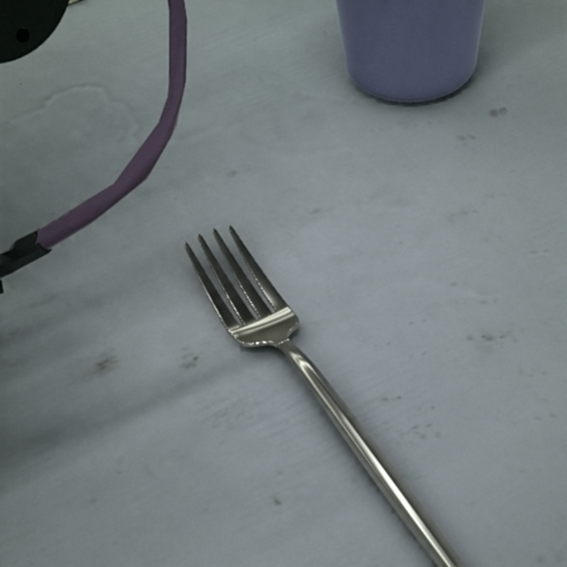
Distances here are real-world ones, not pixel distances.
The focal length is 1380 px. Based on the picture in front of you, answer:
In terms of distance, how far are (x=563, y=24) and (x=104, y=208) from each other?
34.7 centimetres

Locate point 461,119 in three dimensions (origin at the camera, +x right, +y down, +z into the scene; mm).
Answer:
(82, -76, 640)

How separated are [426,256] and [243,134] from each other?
120mm

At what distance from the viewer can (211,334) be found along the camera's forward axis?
55.0cm

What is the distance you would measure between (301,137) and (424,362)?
0.153m

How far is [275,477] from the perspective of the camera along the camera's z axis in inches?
19.48

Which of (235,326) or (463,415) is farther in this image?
(235,326)

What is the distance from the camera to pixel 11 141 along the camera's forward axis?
65.3 centimetres

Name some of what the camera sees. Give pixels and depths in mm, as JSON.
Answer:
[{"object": "silver utensil", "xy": [270, 322], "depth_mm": 549}]

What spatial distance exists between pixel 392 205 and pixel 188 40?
6.63 inches

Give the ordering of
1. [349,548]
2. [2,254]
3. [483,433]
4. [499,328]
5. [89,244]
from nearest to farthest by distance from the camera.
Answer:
[2,254]
[349,548]
[483,433]
[499,328]
[89,244]

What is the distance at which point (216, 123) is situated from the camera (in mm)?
651

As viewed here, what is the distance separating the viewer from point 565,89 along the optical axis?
65.2 centimetres

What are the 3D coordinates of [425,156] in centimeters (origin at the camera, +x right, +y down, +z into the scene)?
(6.4, -5.7, 62.2)

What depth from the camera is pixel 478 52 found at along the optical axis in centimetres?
67.8

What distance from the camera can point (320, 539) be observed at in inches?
18.64

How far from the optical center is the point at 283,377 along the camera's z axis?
0.530m

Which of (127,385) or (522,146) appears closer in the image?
(127,385)
